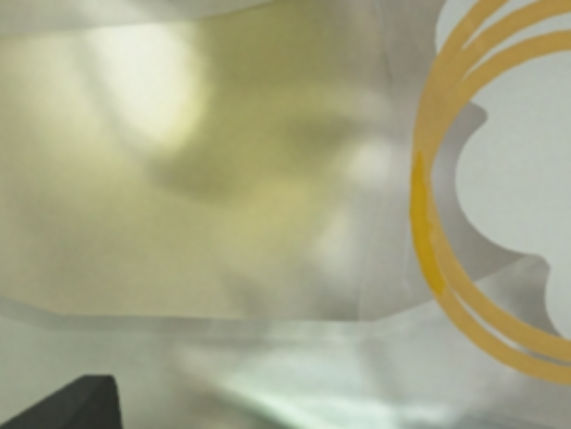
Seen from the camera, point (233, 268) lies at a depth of 184 mm.
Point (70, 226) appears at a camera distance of 183 mm.
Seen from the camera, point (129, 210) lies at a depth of 177 mm.
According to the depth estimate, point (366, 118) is 174 mm from the camera.
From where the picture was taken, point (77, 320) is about 191 mm away.
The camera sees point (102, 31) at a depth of 168 mm.
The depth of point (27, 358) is 191 mm.
